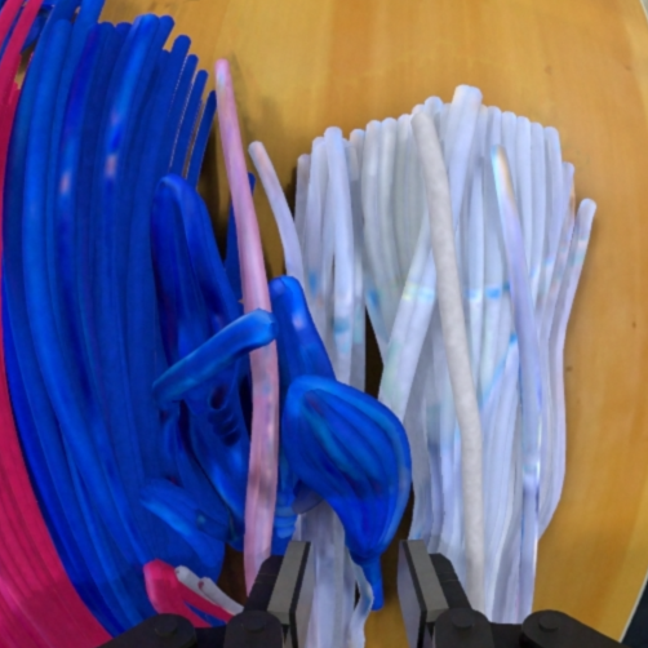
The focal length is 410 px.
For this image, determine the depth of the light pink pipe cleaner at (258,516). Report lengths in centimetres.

11 cm.

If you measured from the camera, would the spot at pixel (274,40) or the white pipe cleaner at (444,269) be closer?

The white pipe cleaner at (444,269).

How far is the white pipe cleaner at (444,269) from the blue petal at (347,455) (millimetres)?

54 mm.

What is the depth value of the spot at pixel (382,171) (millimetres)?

118 mm.

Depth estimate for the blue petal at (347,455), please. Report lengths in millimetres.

103 mm.

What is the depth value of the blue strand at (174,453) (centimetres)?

12 cm.

